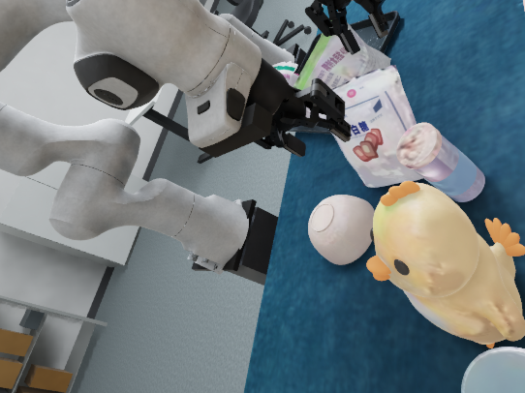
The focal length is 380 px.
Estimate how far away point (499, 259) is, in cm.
38.4
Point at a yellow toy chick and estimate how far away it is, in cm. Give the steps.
Location: (466, 300)
Edge pixels: (373, 226), (520, 299)
Size in pixels = √((520 − 373)² + (299 − 226)²) = 164 px
Real size ≈ 16.0 cm
Depth = focal length × real size ÷ size in pixels = 380 × 16.0 ÷ 164 = 37.1 cm
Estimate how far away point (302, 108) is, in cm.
45.2
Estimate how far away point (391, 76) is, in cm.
50.1
